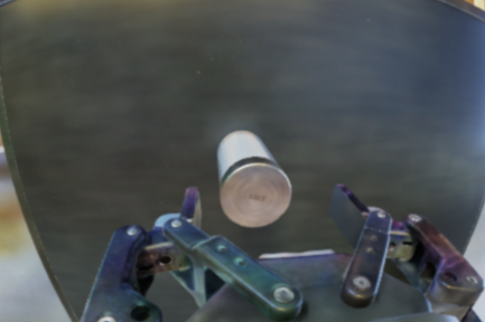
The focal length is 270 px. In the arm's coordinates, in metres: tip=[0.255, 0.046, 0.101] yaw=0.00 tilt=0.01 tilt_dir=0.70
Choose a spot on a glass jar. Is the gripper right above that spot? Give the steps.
Glass jar: at (233, 152)
Spot straight below the gripper: (248, 152)
Offset right in the image: about -0.019 m
Offset up in the image: about 0.017 m
Image right, in the arm's axes = (cos(yaw), sin(yaw)) = (cos(0.00), sin(0.00)) = (1.000, 0.000)
Image up, in the arm's axes = (-sin(yaw), cos(yaw)) = (0.000, 1.000)
Move = offset right * image right + offset up * image up = -0.019 * (1.000, 0.000) + 0.017 * (0.000, 1.000) = (-0.019, 0.017) m
Goal = tip + move = (0.255, 0.046) + (-0.019, 0.017) = (0.236, 0.063) m
Length of the move = sqrt((-0.019)^2 + 0.017^2) = 0.025 m
Lined up (within 0.02 m)? 0.025 >= 0.02, so no
